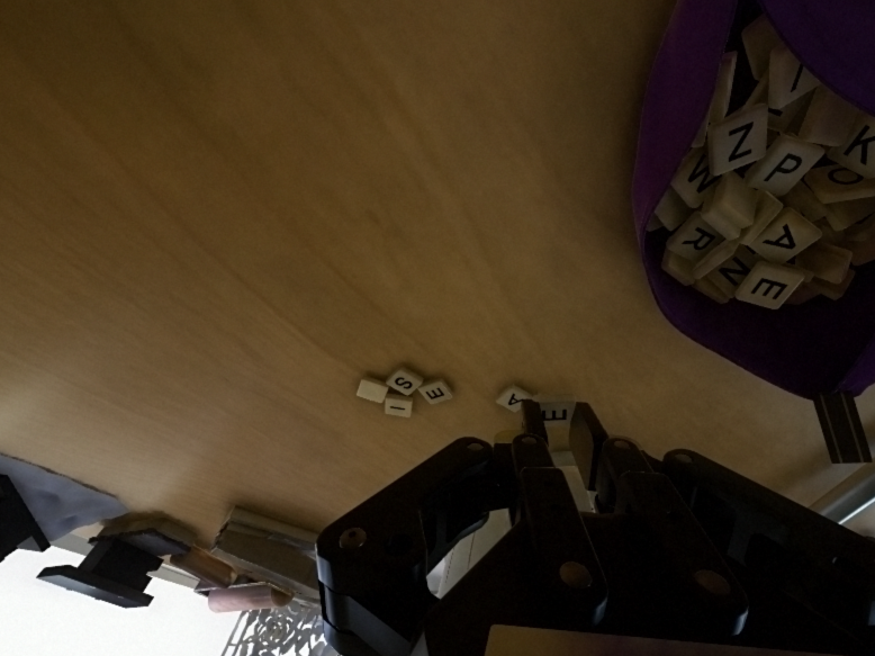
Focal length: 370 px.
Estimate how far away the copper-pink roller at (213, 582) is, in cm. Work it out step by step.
Physical size ≈ 13.0 cm
Opposite edges: (171, 563), (269, 608)
Apparent size = √((269 − 171)² + (608 − 563)²) = 108 px
Depth = focal length × physical size ÷ apparent size = 370 × 13.0 ÷ 108 = 44.5 cm
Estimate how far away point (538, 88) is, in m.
0.148
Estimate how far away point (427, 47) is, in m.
0.141
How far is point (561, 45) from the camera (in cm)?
13.9
